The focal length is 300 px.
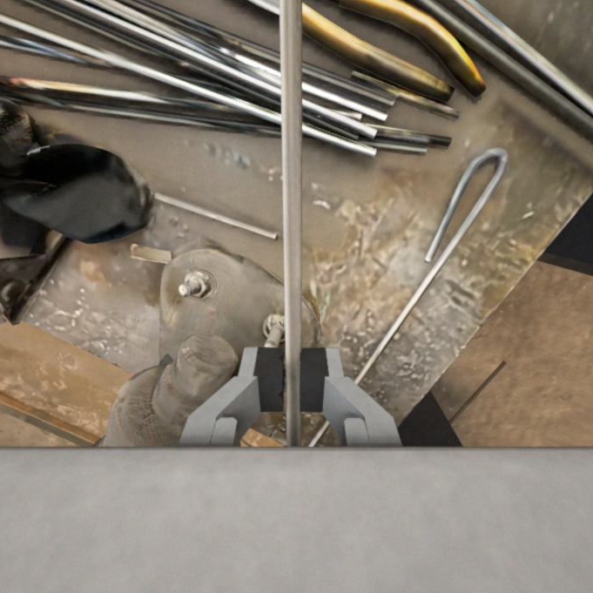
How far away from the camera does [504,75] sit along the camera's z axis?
20.5cm

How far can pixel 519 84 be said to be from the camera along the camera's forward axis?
205mm

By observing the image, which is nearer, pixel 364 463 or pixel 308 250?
pixel 364 463

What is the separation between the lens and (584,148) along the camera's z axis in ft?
0.700

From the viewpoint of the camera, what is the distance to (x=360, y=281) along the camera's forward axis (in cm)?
25.2

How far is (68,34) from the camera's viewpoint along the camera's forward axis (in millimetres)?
215

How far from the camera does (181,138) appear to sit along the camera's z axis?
22.9cm

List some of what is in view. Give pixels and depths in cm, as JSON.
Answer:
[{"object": "steel rod", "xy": [253, 92], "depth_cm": 20.6}, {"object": "triangular metal bracket", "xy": [12, 280], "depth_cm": 24.8}, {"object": "yellow handled pliers", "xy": [367, 1], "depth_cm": 18.9}]

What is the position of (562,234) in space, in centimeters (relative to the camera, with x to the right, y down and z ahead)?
(48.4, -11.1, 56.2)

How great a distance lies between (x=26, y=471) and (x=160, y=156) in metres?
0.228

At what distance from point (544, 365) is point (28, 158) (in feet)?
5.231

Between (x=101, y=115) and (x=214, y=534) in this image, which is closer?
(x=214, y=534)

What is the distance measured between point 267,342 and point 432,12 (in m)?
0.228

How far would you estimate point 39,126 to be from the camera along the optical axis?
23.3cm

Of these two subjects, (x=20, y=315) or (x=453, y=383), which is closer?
(x=20, y=315)

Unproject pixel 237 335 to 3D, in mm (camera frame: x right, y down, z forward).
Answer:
(-50, 33, 253)

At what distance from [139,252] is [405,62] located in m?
0.235

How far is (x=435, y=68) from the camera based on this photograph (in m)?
0.206
